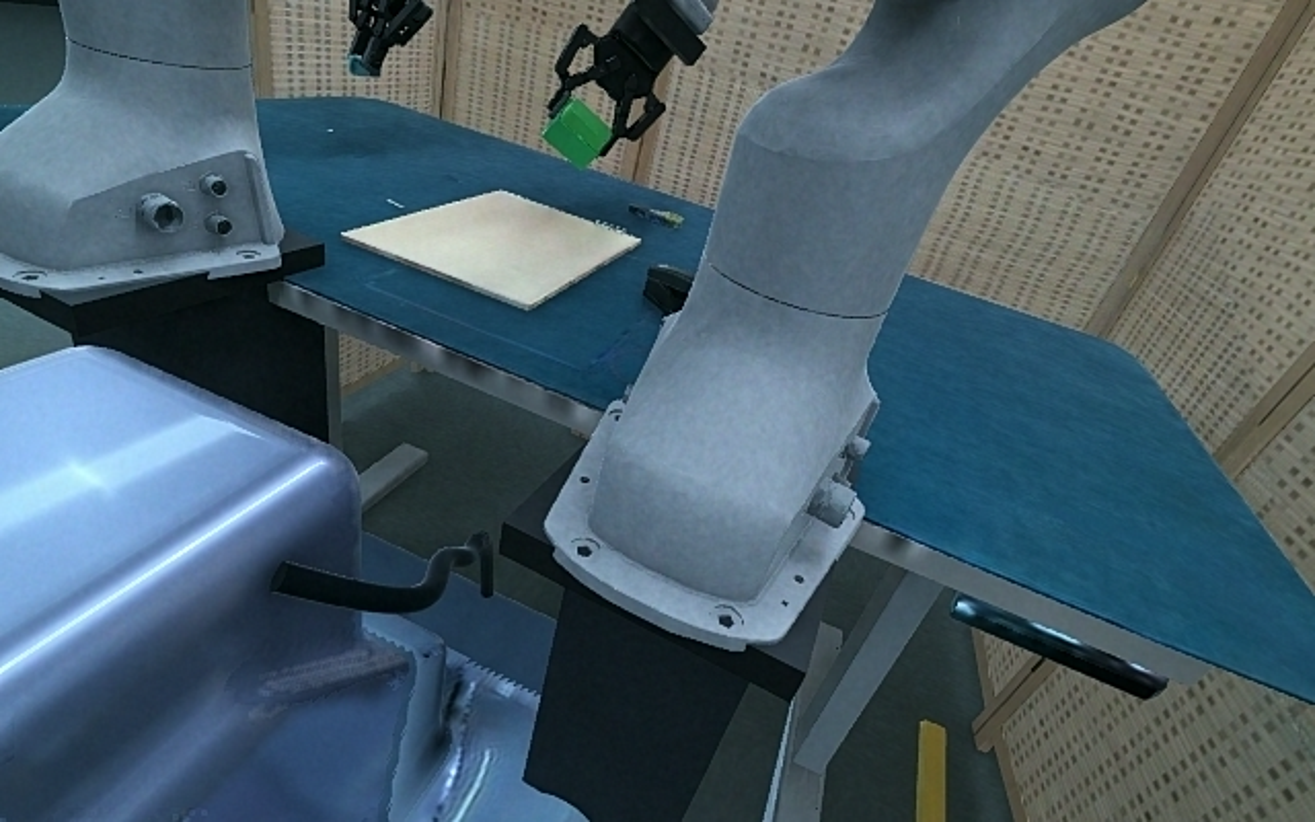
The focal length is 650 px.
The green toy block measures 65 millimeters across.
The beige notepad has a depth from the camera of 700 millimeters.
From the lens, the green toy block is about 769 millimeters away.
